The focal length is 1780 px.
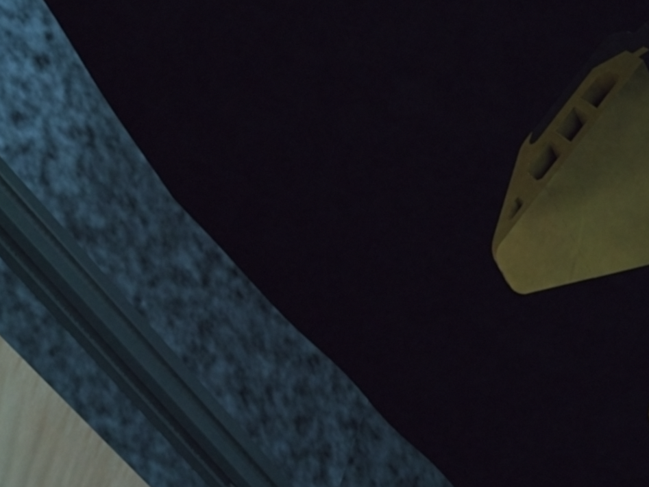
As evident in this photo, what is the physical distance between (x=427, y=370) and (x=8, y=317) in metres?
0.468

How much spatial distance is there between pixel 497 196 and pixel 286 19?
241 millimetres

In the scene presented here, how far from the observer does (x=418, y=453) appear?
182.6 cm

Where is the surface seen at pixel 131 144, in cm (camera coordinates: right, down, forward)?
(-17.7, -9.1, 163.4)

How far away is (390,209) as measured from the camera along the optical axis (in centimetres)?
160.0

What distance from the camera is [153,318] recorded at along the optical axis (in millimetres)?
1578

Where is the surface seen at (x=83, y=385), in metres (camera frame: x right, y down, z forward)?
(-0.200, 0.118, 1.481)

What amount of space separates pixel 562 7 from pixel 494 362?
1.382ft

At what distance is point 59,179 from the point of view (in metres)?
1.544

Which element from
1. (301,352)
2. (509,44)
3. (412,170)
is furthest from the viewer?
(301,352)

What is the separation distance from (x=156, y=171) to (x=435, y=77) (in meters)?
0.302

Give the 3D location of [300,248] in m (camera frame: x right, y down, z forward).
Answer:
(-0.022, 0.004, 1.659)

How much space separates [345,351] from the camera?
5.731ft

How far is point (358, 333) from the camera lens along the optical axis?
1723mm

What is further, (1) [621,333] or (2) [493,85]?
(1) [621,333]

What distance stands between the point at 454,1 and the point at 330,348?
440 millimetres

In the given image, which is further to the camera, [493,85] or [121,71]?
[121,71]

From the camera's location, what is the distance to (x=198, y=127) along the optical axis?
1603 millimetres

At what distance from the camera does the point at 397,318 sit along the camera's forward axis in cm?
169.5

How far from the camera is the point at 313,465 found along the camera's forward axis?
1.684 meters

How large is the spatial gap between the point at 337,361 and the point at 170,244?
0.760 ft

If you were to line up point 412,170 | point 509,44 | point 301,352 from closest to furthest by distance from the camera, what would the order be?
point 509,44 < point 412,170 < point 301,352

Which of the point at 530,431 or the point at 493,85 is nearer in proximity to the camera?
the point at 493,85
